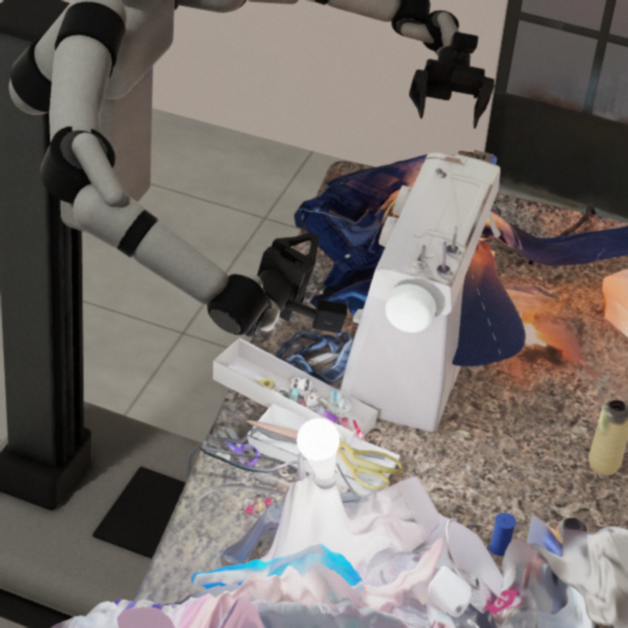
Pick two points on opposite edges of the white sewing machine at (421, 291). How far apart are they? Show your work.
Real size ≈ 43.2 cm
Edge pixels: (383, 419), (464, 151)
Size in pixels = √((464 − 383)² + (419 − 151)²) = 280 px
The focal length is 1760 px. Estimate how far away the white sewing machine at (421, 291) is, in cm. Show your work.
Distance from the camera = focal length × real size ÷ size in pixels = 1760 × 43.2 ÷ 280 = 271.5 cm
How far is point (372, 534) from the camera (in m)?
2.392
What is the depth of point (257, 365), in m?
2.735
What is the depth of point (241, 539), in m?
2.461
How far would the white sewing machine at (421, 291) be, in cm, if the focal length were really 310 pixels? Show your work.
Distance from the camera = focal length × real size ÷ size in pixels = 310 × 43.2 ÷ 280 = 47.8 cm
